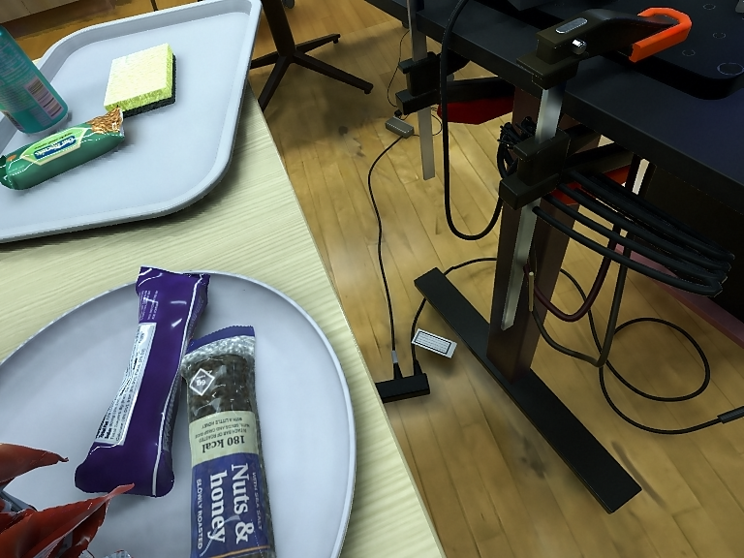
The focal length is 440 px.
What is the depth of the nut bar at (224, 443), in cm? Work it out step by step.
True size ≈ 3.7 cm
Opposite edges: (190, 445), (261, 441)
Size in the image = √((261 - 190)² + (445 - 441)²) = 71 px
Depth = focal length · true size / size in the image = 440 · 3.7 / 71 = 22.9 cm
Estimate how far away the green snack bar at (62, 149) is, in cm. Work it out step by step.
True size ≈ 3.9 cm
Opposite edges: (55, 133), (71, 169)
Size in the image = √((71 - 55)² + (169 - 133)²) = 39 px
Depth = focal length · true size / size in the image = 440 · 3.9 / 39 = 44.0 cm
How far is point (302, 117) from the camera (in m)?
1.720
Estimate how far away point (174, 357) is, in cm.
26.1
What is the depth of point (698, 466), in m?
0.823
